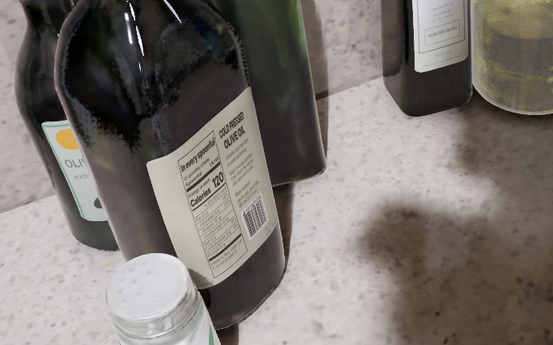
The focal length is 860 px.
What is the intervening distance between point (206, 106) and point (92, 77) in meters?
0.056

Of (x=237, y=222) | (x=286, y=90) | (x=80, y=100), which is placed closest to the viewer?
(x=80, y=100)

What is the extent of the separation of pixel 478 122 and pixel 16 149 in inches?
12.74

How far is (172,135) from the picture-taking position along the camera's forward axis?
405 mm

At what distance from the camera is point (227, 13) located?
49.5 cm

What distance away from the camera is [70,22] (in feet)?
1.317

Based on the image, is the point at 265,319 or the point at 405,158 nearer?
the point at 265,319

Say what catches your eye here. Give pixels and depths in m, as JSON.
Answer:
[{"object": "large olive oil bottle", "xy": [190, 102], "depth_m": 0.406}]

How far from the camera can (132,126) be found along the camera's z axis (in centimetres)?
39.7

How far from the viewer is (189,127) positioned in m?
0.412

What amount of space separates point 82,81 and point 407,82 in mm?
273

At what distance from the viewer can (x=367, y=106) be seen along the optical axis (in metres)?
0.643

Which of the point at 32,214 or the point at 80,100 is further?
the point at 32,214

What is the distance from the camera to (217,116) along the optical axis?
1.395 ft

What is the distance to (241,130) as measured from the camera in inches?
17.52

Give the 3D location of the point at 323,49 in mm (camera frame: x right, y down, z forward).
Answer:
(35, -92, 635)

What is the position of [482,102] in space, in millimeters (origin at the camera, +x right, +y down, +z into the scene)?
(151, -52, 626)

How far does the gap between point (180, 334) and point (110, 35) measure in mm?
143
